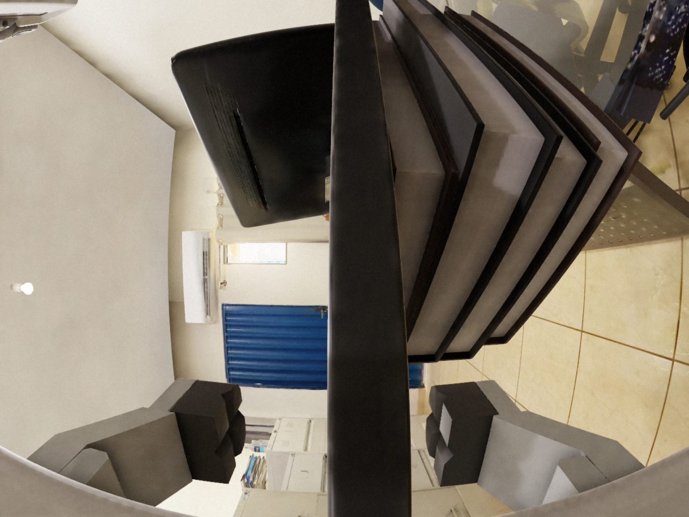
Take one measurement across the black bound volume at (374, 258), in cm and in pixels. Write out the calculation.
Real size: about 2.1 cm
Opposite edges: (328, 258), (401, 258)
Size in the image = 401 - 328 = 73 px
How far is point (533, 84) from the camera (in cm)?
17.6
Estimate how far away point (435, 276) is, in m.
0.187
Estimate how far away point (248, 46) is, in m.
0.410
